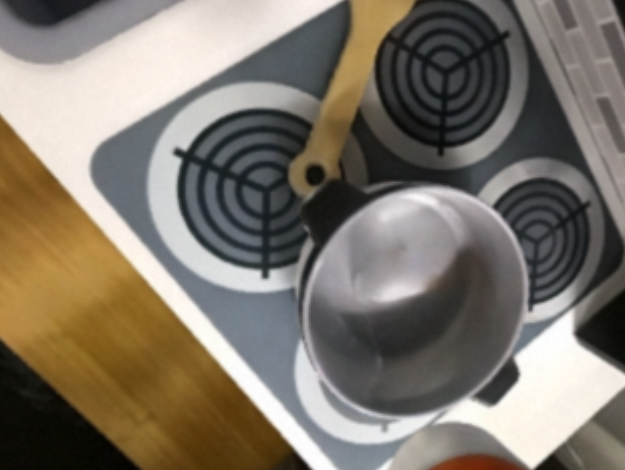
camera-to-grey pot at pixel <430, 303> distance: 30.9 centimetres
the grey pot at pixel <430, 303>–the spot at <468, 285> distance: 2.8 centimetres
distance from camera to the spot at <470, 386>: 26.3 centimetres
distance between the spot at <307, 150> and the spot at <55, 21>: 16.4 centimetres
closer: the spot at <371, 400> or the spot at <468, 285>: the spot at <371, 400>
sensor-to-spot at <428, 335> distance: 31.3 centimetres
